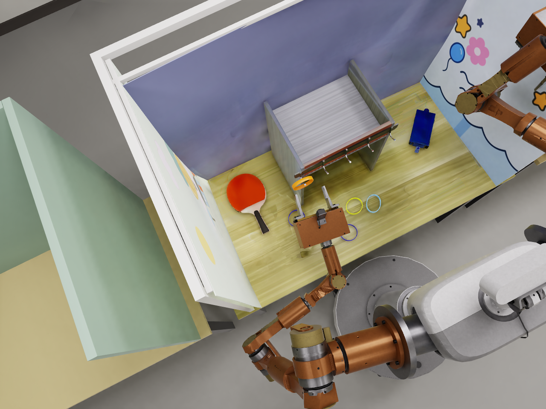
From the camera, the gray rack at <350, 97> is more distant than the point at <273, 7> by 0.4 m.
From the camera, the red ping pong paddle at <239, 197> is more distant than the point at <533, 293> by 0.9 m.
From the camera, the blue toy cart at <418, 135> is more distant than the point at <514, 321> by 0.7 m.
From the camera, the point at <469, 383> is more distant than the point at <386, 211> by 0.5 m.
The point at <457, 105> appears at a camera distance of 1.1 m.
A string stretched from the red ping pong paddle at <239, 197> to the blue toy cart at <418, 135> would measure 0.7 m.
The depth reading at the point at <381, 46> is 1.3 m.
